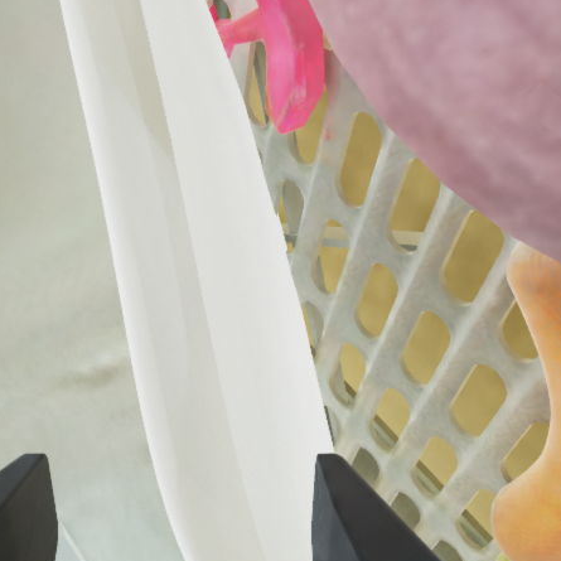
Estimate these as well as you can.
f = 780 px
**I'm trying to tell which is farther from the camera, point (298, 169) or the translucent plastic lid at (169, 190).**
point (298, 169)

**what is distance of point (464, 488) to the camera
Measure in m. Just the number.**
0.171

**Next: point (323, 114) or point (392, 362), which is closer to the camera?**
point (392, 362)

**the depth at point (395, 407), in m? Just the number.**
0.254

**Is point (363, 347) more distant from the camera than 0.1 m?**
Yes

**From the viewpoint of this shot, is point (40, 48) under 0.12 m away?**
No

